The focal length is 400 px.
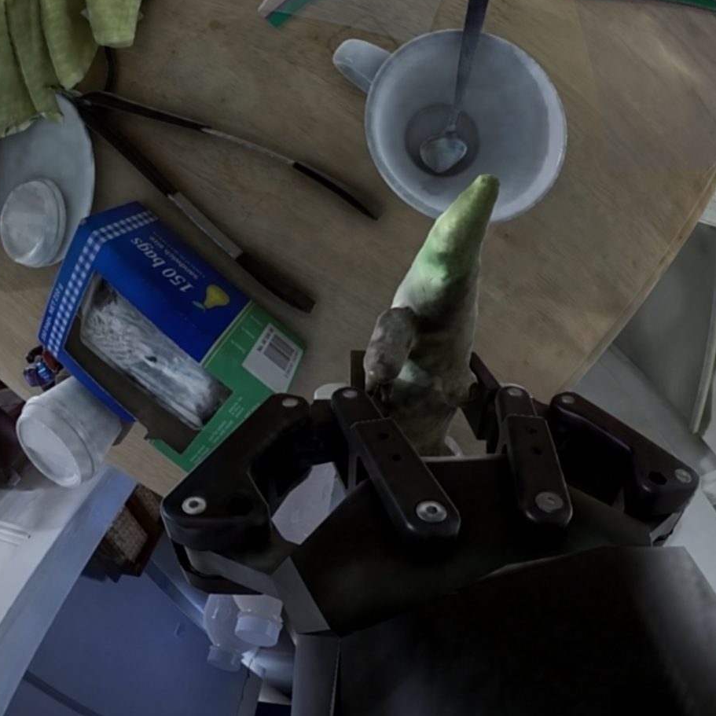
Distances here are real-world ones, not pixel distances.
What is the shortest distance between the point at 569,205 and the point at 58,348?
420mm

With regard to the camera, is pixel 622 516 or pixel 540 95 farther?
pixel 540 95

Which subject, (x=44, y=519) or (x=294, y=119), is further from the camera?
(x=44, y=519)

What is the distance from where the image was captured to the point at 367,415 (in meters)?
0.112

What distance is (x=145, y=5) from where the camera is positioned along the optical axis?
0.201 meters

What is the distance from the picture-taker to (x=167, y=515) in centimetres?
7.2

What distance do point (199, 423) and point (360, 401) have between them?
0.228 meters

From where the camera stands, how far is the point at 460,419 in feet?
1.167

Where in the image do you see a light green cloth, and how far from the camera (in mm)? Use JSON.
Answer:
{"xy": [27, 38], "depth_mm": 168}

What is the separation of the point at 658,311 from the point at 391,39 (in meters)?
0.553

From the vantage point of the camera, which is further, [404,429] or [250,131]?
[250,131]

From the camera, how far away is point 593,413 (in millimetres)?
112

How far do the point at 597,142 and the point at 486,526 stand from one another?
0.296m

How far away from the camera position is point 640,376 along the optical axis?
0.629 meters

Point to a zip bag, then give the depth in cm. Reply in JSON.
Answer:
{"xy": [667, 111], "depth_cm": 20.7}

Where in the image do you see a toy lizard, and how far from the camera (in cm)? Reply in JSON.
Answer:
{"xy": [432, 379], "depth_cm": 14.1}

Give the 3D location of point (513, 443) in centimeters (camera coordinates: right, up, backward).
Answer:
(3.9, -2.2, -9.3)

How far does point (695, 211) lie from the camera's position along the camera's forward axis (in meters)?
0.244

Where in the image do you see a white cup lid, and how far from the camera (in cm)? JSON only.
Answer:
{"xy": [20, 222], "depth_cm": 26.4}

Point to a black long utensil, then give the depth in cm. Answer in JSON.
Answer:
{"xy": [279, 287], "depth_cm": 28.9}

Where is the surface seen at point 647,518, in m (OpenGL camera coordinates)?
(0.075, -0.043, -0.079)

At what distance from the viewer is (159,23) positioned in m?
0.210
